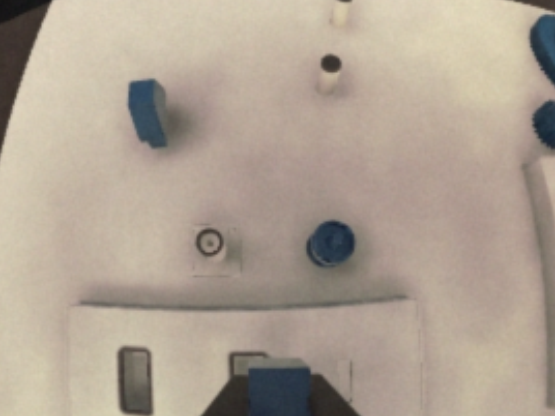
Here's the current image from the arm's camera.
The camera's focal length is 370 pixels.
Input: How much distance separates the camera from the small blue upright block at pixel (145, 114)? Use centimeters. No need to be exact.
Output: 11 cm
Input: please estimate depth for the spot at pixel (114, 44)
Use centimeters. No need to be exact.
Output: 15 cm
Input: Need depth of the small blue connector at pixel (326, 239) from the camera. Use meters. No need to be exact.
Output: 0.11 m
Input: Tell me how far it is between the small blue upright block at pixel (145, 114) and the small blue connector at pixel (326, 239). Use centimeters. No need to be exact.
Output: 7 cm
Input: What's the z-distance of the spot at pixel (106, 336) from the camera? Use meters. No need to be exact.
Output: 0.10 m
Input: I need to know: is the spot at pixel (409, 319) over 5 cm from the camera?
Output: Yep
